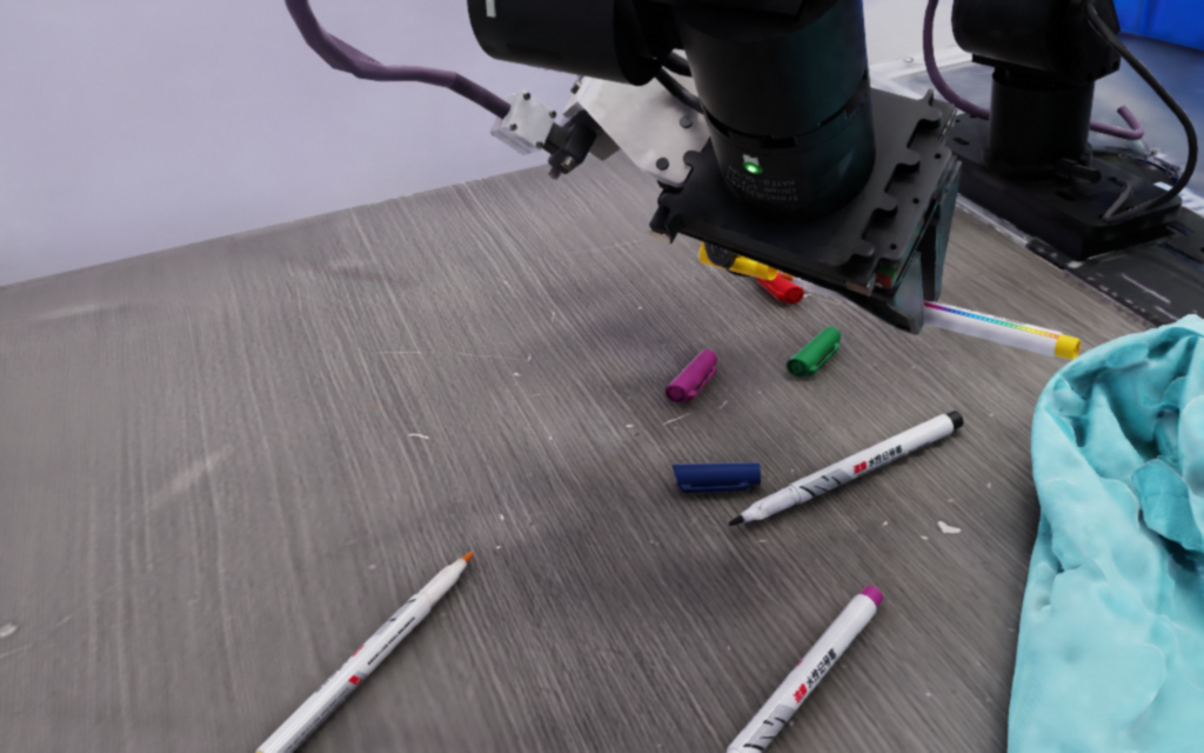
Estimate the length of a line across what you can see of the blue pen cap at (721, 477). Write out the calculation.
Actual size ≈ 4.0 cm
Edges: (675, 479), (760, 477)
Apparent size = √((760 - 675)² + (479 - 477)²) = 85 px
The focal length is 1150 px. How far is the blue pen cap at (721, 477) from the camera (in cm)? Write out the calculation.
Depth = focal length · actual size / apparent size = 1150 · 4.0 / 85 = 54.1 cm
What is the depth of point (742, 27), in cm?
32.8
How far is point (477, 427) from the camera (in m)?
0.613
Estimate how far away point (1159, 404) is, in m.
0.500
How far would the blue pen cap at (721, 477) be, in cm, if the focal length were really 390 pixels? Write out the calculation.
Depth = focal length · actual size / apparent size = 390 · 4.0 / 85 = 18.4 cm
